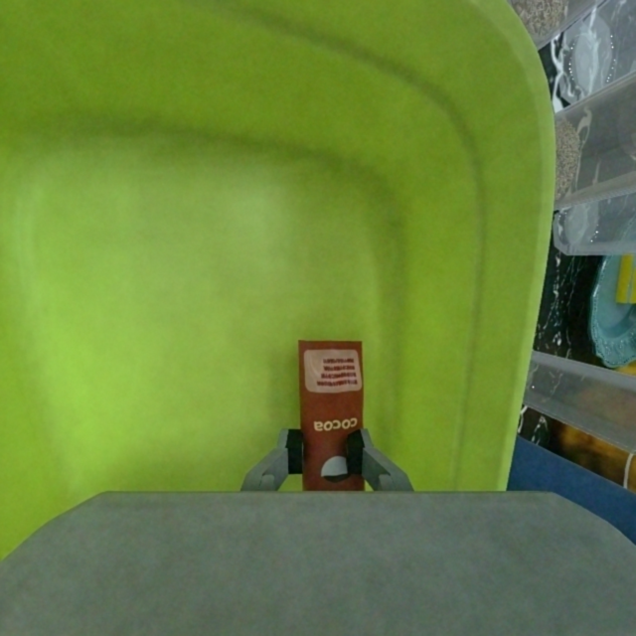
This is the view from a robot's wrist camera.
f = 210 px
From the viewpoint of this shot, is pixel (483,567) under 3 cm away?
no
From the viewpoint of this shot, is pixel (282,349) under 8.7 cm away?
no
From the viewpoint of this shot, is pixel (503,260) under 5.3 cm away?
no
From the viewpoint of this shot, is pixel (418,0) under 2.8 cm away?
no
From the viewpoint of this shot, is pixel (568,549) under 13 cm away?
yes
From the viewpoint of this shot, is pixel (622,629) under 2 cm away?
no
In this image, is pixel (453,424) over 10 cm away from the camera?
yes
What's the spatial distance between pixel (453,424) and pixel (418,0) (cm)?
20.6 cm
